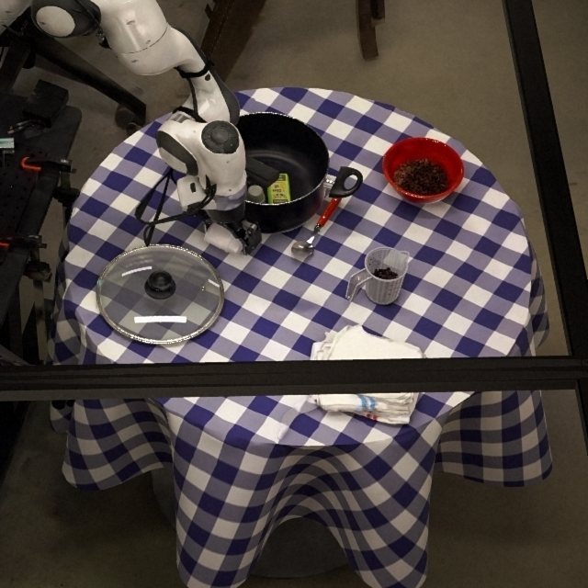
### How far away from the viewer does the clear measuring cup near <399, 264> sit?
About 14.5 feet from the camera.

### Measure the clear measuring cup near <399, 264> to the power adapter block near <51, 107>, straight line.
About 2.6 feet, straight-line.

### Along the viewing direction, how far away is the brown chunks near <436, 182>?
Somewhere near 15.2 feet.

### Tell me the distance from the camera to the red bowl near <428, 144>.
Roughly 15.2 feet from the viewpoint.

